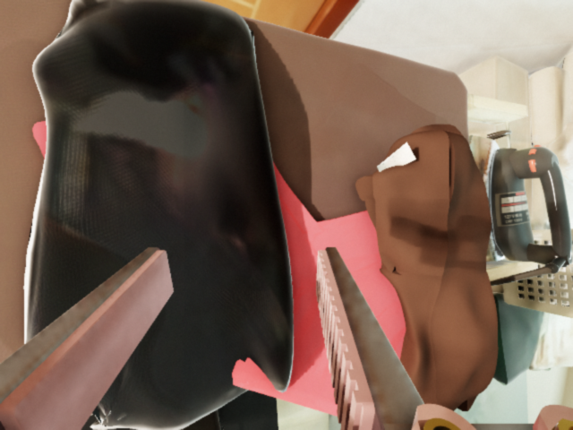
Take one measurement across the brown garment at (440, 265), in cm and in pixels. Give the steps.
Actual size ≈ 29.1 cm
Endpoints: (407, 135), (475, 400)
Size in the image = √((475 − 407)² + (400 − 135)²) = 274 px
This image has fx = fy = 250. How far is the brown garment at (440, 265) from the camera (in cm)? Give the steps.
Distance from the camera = focal length × actual size / size in the image = 250 × 29.1 / 274 = 26.6 cm
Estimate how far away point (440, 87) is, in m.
0.371
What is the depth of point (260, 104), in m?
0.233
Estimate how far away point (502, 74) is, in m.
0.998
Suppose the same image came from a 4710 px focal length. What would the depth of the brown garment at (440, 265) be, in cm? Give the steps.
Distance from the camera = focal length × actual size / size in the image = 4710 × 29.1 / 274 = 500.2 cm
